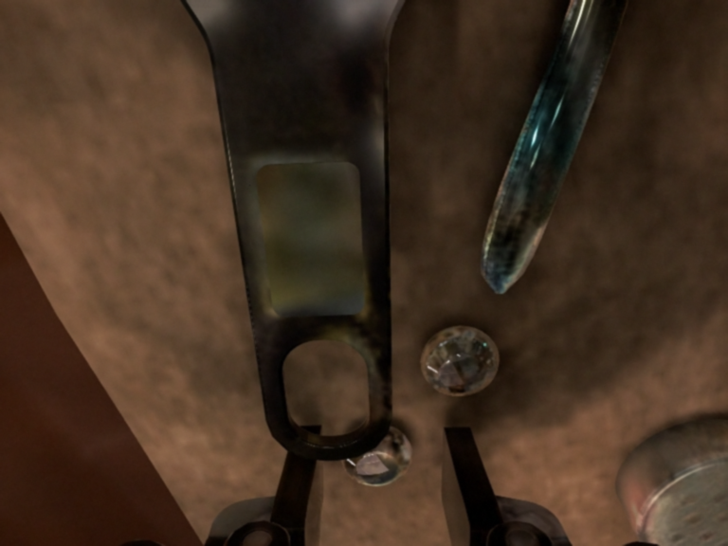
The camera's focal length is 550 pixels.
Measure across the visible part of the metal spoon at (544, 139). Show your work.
True span ~ 1.1 cm
Opposite edges: (521, 131), (575, 151)
Span in the image = sqrt((575 - 521)**2 + (151 - 131)**2) = 58 px
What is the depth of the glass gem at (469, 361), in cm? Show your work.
True span ~ 1.8 cm
Opposite edges: (420, 361), (499, 361)
Span in the image = 499 - 420 = 79 px
Distance from the camera = focal length * true span / span in the image = 550 * 1.8 / 79 = 12.5 cm
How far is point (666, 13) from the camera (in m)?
0.099
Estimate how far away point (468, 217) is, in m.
0.117
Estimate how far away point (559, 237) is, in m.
0.119
